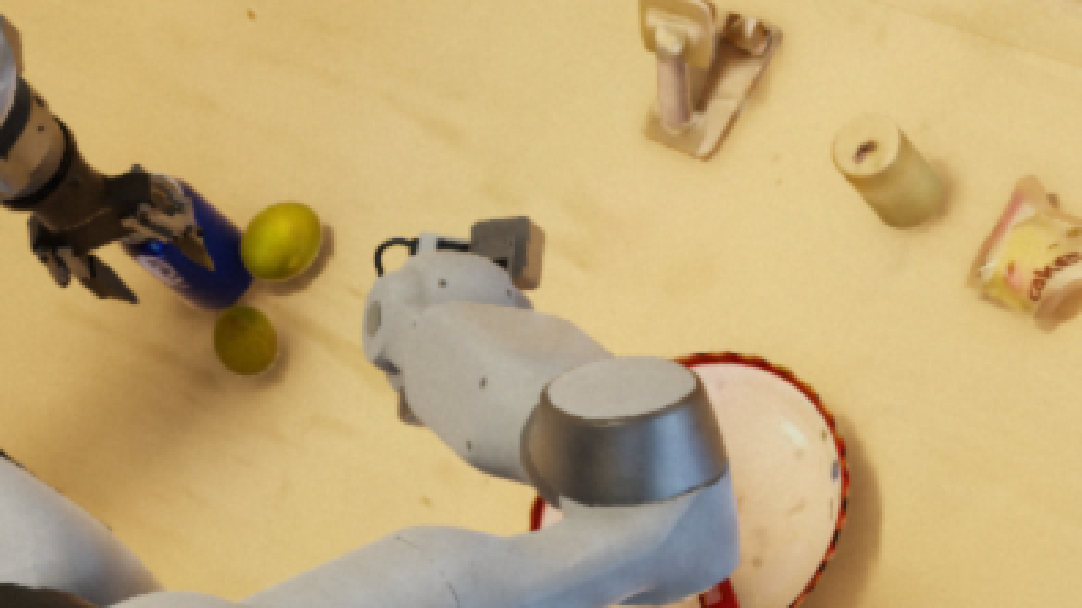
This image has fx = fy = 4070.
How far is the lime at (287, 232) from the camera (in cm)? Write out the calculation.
Actual span ~ 6.3 cm
Opposite edges: (249, 272), (311, 209)
Span in the image = sqrt((311 - 249)**2 + (272 - 209)**2) = 88 px
Distance = focal length * actual span / span in the image = 4070 * 6.3 / 88 = 291.4 cm
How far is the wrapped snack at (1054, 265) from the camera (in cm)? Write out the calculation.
Actual span ~ 7.3 cm
Opposite edges: (1027, 314), (1081, 219)
Span in the image = sqrt((1081 - 1027)**2 + (314 - 219)**2) = 109 px
Distance = focal length * actual span / span in the image = 4070 * 7.3 / 109 = 272.6 cm
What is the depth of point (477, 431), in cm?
227.1
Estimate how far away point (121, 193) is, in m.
2.737
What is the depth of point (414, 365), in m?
2.379
